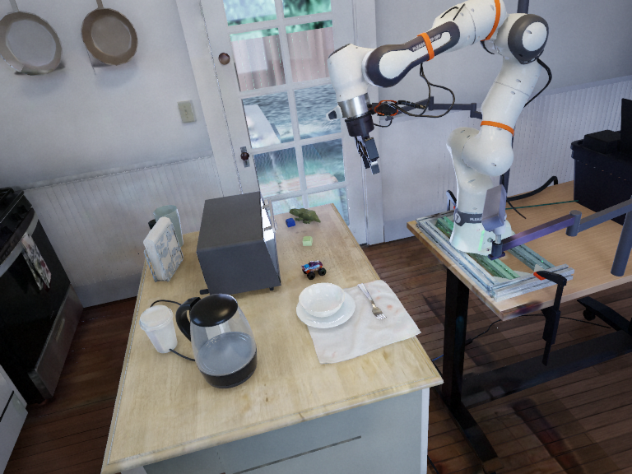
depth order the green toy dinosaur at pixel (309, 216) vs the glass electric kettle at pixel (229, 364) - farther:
green toy dinosaur
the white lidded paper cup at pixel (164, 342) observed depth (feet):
4.0
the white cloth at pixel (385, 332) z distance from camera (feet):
4.0
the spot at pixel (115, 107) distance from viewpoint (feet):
8.0
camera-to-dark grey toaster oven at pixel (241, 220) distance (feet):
4.7
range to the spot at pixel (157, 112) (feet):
8.2
